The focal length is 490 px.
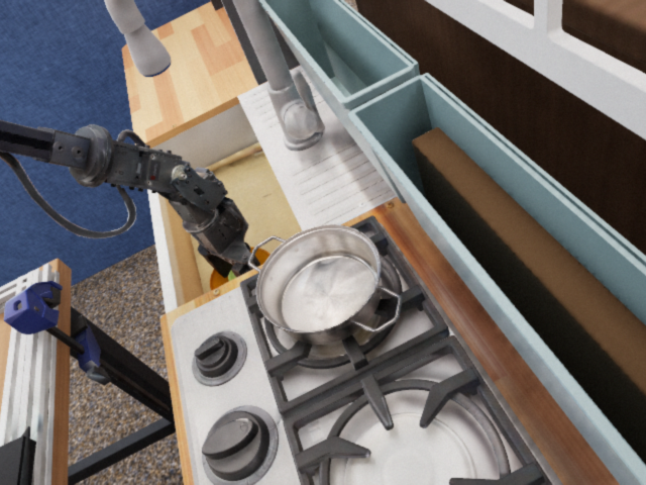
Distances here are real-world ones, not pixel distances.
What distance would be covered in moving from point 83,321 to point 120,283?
84.2cm

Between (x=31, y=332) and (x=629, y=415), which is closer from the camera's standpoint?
(x=629, y=415)

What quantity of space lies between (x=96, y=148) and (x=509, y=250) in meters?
0.301

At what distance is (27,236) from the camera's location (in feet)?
3.953

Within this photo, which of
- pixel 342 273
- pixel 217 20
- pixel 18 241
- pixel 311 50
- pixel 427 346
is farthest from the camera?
pixel 18 241

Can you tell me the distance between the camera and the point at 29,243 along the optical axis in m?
1.218

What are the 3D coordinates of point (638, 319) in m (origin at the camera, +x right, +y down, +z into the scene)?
(0.128, 0.031, 0.199)

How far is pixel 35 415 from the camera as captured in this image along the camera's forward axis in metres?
0.422

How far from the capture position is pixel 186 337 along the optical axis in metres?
0.434

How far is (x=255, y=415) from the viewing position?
0.357 meters

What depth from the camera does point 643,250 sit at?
0.429 metres

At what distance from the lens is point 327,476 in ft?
1.013

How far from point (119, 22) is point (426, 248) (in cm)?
35.1

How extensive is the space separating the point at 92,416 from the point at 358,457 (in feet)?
3.209

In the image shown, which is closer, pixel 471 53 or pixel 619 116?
pixel 619 116

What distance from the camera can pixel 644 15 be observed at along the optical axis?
0.999 feet

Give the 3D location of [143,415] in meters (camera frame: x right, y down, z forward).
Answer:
(-0.382, 0.369, 1.049)
